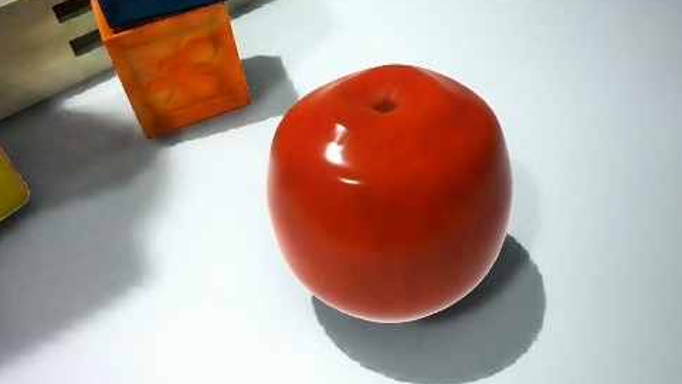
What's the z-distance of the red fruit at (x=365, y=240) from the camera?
About 13.7 cm
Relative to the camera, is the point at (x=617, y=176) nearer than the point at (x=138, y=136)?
Yes
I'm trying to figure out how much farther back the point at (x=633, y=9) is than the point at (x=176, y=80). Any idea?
About 5.3 cm
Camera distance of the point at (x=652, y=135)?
About 23.6 cm
